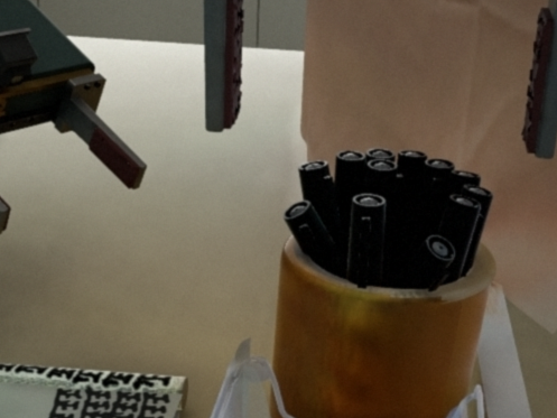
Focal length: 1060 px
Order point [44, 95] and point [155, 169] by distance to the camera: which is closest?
point [44, 95]
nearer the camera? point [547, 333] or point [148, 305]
point [148, 305]
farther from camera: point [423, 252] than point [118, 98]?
no
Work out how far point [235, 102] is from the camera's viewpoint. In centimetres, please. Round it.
32 cm
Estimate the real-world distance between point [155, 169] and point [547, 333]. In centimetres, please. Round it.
152 cm
